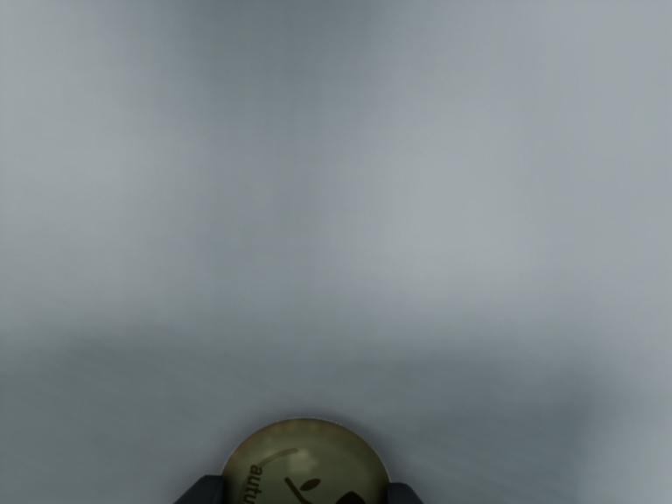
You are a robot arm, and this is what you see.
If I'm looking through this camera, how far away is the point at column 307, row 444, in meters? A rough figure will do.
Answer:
0.11 meters
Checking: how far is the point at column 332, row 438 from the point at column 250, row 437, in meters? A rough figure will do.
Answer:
0.01 meters
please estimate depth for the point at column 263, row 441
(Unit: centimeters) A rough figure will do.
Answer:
11 centimeters
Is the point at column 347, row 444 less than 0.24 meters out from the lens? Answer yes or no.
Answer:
yes
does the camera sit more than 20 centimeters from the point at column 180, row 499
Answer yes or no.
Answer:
no
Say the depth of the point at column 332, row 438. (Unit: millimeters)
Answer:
106 millimeters
